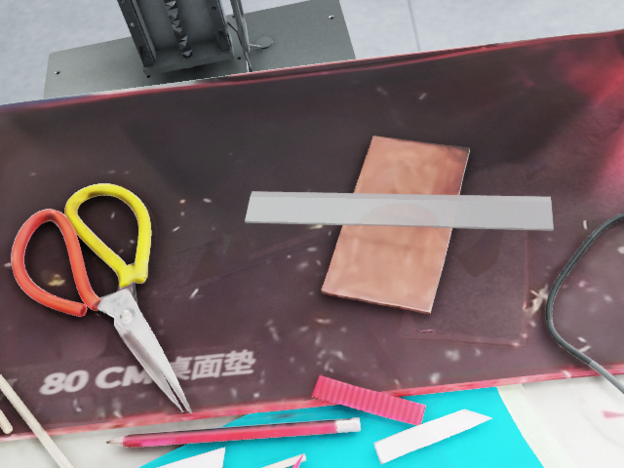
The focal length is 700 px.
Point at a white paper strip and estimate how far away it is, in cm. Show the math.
Location: (454, 421)
Opposite edges: (377, 453), (478, 413)
Apparent span = sqrt((478 - 377)^2 + (453 - 413)^2) = 109 px
Actual span ≈ 6.2 cm
Distance = focal length * actual span / apparent span = 700 * 6.2 / 109 = 39.8 cm
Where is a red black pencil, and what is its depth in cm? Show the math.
Location: (349, 424)
Opposite edges: (106, 442), (359, 424)
Apparent span = sqrt((359 - 106)^2 + (442 - 424)^2) = 254 px
Actual span ≈ 15.2 cm
Distance = focal length * actual span / apparent span = 700 * 15.2 / 254 = 41.9 cm
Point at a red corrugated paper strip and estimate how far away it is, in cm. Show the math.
Location: (394, 407)
Opposite edges: (316, 386), (423, 416)
Apparent span = sqrt((423 - 316)^2 + (416 - 386)^2) = 111 px
Actual span ≈ 6.5 cm
Distance = focal length * actual span / apparent span = 700 * 6.5 / 111 = 41.0 cm
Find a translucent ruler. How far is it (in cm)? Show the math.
Location: (280, 212)
Opposite edges: (247, 205), (552, 213)
Apparent span = sqrt((552 - 247)^2 + (213 - 205)^2) = 305 px
Actual span ≈ 21.0 cm
Distance = focal length * actual span / apparent span = 700 * 21.0 / 305 = 48.2 cm
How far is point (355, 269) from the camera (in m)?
0.464
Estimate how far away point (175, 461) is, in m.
0.413
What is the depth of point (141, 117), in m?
0.578
